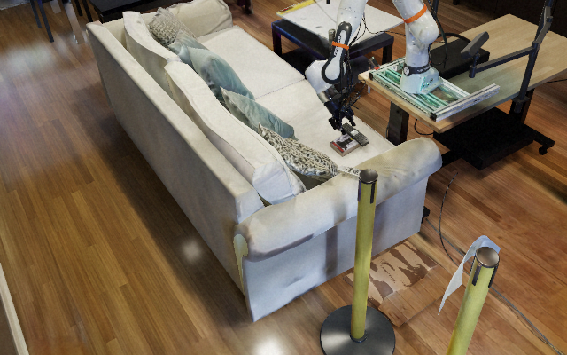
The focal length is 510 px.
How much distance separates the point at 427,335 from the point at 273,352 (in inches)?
28.69

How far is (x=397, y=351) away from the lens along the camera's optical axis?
236.9 centimetres

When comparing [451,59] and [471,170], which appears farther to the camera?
[471,170]

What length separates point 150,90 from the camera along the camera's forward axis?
2.695 metres

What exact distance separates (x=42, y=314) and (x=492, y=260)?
2227 mm

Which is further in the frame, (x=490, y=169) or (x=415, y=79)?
(x=490, y=169)

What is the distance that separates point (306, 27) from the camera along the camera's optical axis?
391.4 centimetres

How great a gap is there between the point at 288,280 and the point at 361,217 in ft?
2.492

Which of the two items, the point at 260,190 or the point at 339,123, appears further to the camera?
the point at 339,123

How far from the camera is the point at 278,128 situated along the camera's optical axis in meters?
2.686

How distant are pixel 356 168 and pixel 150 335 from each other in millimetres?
1287

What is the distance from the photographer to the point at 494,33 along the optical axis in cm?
303.1

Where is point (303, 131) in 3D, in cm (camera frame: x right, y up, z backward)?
(11.0, 25.3, -285.0)

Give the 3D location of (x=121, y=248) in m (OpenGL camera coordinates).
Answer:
(-0.923, -0.407, -2.938)

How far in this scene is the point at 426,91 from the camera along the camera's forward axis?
253.9 centimetres

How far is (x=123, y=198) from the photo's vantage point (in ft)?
10.673

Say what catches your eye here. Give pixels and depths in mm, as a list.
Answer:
- dark remote (356, 134): 2708 mm
- paperback book (339, 146): 2692 mm
- yellow belt post (342, 325): 2447 mm
- white sofa back cushion (233, 131): 2263 mm

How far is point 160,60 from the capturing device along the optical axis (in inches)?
111.48
